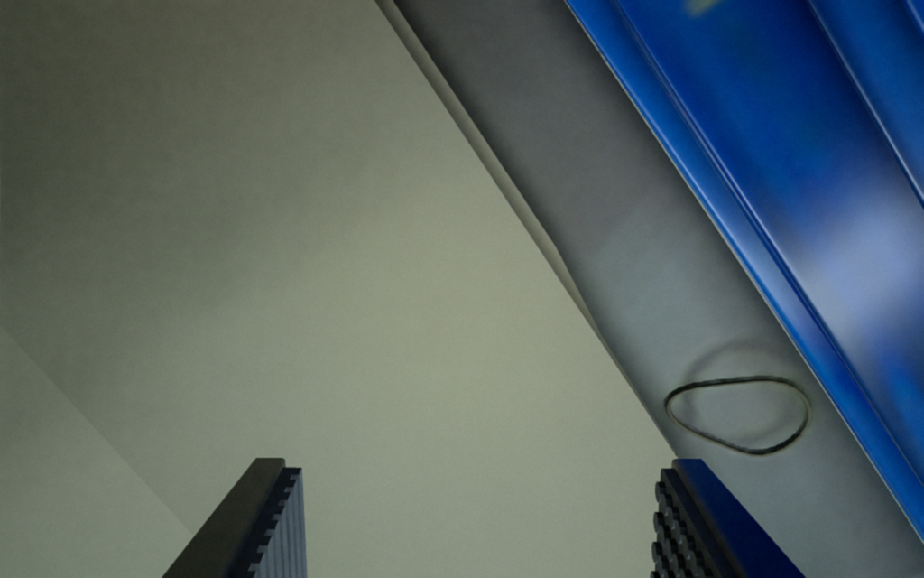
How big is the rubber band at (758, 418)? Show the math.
True size ~ 4.4 cm
Edges: (669, 418), (813, 418)
Size in pixels = 813 - 669 = 144 px
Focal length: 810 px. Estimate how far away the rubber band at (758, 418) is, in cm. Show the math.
Distance from the camera = focal length * true size / size in pixels = 810 * 4.4 / 144 = 24.8 cm
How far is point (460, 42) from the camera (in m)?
0.215
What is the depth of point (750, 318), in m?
0.242
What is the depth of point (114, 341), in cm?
22.8
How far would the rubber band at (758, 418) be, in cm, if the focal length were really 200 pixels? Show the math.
Distance from the camera = focal length * true size / size in pixels = 200 * 4.4 / 144 = 6.1 cm
